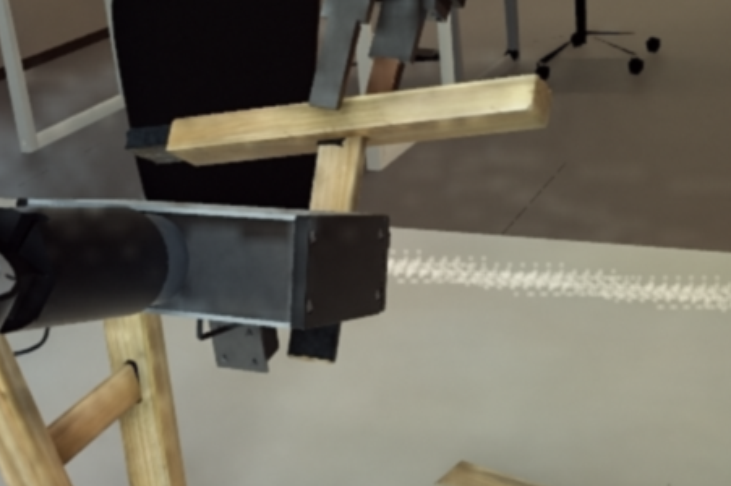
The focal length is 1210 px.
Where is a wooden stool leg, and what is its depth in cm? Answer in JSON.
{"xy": [514, 104], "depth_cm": 59.9}
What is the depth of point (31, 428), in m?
0.689
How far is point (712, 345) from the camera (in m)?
1.021
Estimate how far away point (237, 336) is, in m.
0.563
